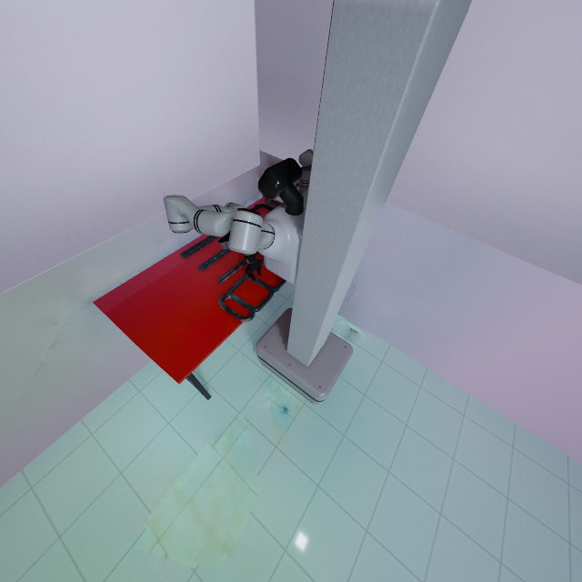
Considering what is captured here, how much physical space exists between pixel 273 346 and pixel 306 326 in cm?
48.4

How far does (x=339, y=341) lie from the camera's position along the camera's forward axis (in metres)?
1.507

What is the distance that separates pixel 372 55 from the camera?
1.187 ft

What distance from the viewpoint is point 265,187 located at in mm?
744

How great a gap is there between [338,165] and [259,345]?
1170mm

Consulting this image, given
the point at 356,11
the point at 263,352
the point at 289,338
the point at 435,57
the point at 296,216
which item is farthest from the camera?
the point at 263,352

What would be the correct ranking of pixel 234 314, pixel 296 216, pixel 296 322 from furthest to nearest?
pixel 296 322 > pixel 234 314 > pixel 296 216

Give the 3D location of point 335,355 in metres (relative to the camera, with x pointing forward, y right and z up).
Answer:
(1.449, 0.274, -0.399)

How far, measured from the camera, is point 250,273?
1044mm

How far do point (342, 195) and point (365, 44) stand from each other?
0.243 m

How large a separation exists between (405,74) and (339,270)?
17.35 inches

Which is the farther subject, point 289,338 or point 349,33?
point 289,338

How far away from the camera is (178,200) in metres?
0.688

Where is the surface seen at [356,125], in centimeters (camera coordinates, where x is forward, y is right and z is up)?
(43.5, 12.3, 30.8)

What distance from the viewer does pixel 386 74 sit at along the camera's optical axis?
366 millimetres

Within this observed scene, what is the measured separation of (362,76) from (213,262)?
97.5 cm

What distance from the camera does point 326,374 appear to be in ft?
4.505

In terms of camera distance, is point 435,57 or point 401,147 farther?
point 401,147

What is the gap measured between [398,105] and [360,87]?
74 mm

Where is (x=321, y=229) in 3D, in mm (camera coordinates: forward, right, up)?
(644, 84, 170)

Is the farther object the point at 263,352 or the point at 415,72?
the point at 263,352

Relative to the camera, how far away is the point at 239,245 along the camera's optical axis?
2.011 feet

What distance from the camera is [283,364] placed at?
1392mm
